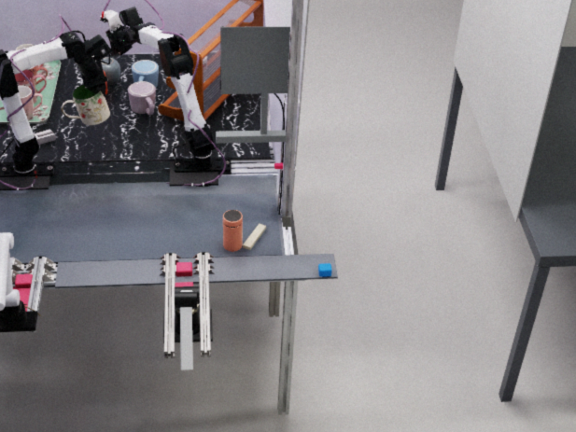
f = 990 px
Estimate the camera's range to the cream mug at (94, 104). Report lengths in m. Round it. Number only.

3.4

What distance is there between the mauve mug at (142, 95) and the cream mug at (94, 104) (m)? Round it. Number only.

0.3

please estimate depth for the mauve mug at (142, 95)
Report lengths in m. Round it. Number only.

3.7

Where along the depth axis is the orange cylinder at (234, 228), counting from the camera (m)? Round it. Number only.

3.1

